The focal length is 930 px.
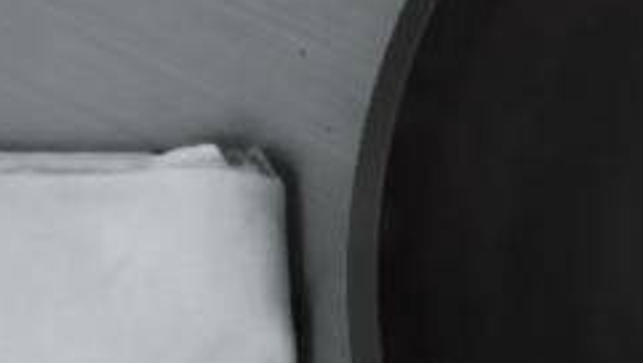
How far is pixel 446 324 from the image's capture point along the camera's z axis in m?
0.247

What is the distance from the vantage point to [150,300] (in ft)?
0.791

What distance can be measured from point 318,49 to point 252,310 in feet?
0.268

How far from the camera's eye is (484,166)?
0.259m

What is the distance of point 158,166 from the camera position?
246mm

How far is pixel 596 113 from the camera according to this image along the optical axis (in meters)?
0.263

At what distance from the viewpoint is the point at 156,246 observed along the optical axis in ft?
0.796

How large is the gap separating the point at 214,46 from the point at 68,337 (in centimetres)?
9.5

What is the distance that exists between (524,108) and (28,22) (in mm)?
149

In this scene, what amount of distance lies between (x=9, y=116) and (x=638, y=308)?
0.188m

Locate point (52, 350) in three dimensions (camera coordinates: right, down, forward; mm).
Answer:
(-71, 45, 242)

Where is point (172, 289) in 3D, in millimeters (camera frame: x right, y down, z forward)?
(-39, 28, 241)

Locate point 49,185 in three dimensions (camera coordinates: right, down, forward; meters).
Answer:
(-0.075, 0.001, 0.254)

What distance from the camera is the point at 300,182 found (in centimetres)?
26.8

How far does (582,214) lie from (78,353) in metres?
0.141

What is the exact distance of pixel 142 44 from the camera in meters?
0.277

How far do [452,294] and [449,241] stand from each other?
0.014 metres

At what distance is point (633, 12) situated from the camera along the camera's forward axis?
10.51 inches
